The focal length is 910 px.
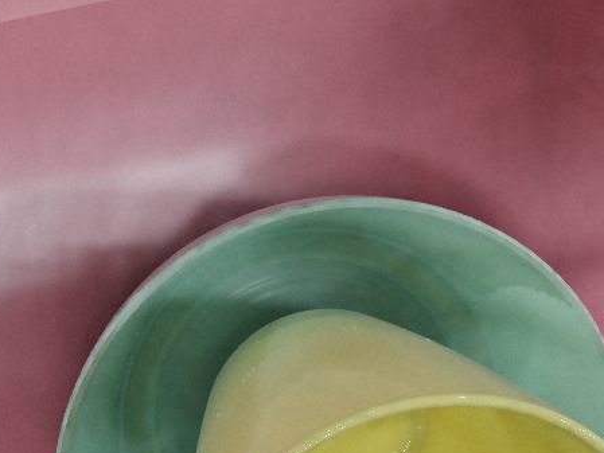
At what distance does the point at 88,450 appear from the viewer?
7.72 inches

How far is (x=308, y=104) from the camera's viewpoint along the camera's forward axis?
8.55 inches

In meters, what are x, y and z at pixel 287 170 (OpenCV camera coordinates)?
(-0.004, -0.013, 0.219)

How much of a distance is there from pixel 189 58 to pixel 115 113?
0.021 meters

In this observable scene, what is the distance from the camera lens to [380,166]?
0.732 ft

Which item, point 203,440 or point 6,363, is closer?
point 203,440

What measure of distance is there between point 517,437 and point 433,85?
0.285ft

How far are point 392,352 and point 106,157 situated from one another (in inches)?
3.61

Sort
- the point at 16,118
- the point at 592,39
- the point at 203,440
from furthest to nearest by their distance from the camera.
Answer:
the point at 592,39
the point at 16,118
the point at 203,440

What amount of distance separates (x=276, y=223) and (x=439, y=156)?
0.150ft

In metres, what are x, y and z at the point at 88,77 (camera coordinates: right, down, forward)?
(-0.049, -0.034, 0.207)

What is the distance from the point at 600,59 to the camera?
229 mm

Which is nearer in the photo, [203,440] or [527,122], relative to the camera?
[203,440]

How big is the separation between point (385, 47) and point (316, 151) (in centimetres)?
2.9

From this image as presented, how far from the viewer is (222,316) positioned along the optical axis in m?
0.217

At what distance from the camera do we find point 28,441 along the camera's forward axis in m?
0.218

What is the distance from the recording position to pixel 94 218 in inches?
8.35

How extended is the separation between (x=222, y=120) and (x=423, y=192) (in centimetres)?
5.2

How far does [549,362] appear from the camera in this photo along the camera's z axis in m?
0.211

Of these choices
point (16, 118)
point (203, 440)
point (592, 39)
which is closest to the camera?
point (203, 440)

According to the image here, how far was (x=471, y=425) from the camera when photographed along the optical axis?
0.652 ft

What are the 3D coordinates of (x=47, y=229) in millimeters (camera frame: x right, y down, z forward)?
(-59, 1, 210)

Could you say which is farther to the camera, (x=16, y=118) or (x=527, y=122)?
(x=527, y=122)
